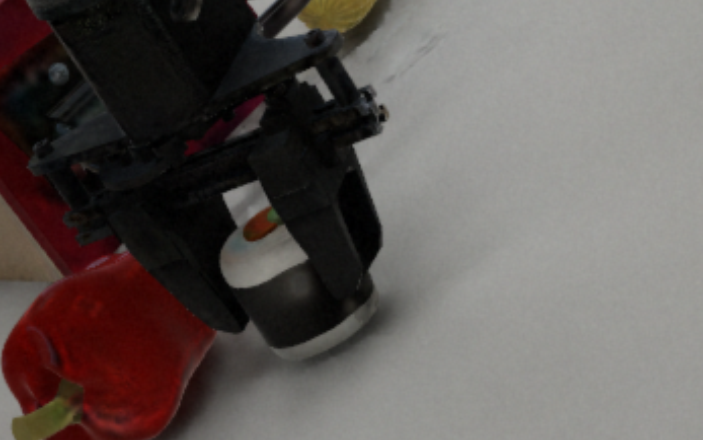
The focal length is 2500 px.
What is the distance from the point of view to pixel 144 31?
643 mm

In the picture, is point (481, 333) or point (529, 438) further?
point (481, 333)

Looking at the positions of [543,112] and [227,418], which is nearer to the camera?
[227,418]

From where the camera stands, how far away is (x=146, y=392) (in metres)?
0.691

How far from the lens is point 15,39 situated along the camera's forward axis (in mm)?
814

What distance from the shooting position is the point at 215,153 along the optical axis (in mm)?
675

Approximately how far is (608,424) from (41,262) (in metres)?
0.313

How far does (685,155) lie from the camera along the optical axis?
662 millimetres

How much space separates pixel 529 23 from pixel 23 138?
6.66 inches

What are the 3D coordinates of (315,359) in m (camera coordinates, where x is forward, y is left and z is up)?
(0.688, 0.010, -0.039)

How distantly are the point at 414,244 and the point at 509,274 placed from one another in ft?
0.178

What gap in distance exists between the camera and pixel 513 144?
728mm

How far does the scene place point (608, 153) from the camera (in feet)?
2.259

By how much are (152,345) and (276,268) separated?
0.047 m

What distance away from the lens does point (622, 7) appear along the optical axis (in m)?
0.763

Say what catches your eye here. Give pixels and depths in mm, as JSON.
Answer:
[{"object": "red bell pepper", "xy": [73, 345], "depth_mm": 684}]

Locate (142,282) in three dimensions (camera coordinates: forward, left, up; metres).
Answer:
(0.710, 0.059, -0.018)
